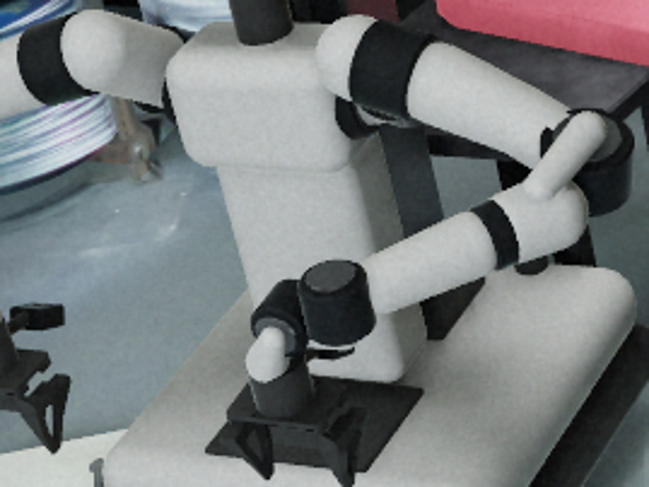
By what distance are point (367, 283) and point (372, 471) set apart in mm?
465

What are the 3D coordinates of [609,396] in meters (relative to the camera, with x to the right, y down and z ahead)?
(0.317, 0.171, 3.096)

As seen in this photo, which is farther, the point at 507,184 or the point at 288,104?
the point at 507,184

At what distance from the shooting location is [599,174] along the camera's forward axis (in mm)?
2548

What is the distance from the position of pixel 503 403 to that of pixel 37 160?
3.764 feet

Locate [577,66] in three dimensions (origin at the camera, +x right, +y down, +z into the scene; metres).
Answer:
(0.294, -0.206, 3.231)

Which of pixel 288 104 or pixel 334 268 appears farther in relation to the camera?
pixel 288 104

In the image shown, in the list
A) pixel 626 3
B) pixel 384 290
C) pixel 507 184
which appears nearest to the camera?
pixel 384 290

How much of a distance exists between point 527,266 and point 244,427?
623 millimetres

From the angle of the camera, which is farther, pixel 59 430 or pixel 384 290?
pixel 59 430

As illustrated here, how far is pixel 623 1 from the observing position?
322.9 cm

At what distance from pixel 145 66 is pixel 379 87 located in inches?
12.52

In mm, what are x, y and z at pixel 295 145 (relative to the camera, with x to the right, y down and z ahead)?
(-30, -100, 2826)

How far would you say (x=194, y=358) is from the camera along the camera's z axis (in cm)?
317.6

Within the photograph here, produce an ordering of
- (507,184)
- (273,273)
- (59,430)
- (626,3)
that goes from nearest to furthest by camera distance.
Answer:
(59,430) → (273,273) → (626,3) → (507,184)

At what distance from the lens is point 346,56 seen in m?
2.673

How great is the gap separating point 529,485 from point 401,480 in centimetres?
16.5

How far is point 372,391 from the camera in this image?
3.020 metres

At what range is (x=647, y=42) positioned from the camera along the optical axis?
316.3cm

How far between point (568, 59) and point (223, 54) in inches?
22.32

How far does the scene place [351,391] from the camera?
3.029 metres

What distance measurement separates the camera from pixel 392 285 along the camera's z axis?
8.165ft

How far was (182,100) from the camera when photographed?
2863mm
